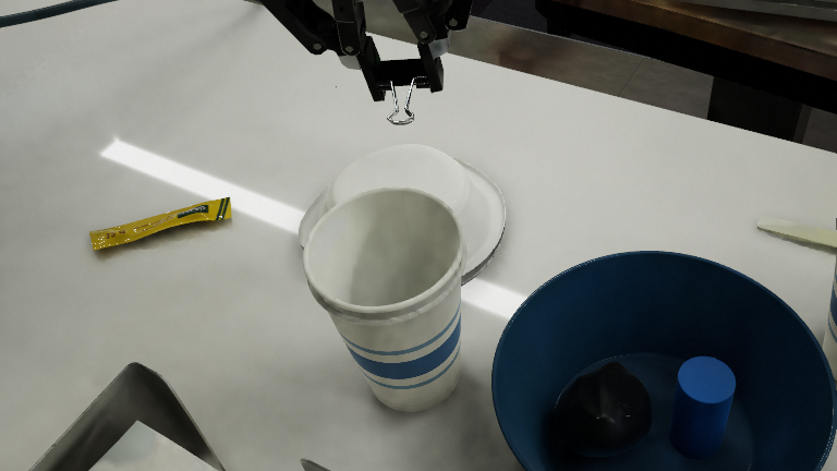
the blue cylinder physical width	0.028 m
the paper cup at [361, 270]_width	0.088 m
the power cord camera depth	0.752 m
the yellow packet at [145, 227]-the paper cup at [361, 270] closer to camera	the paper cup
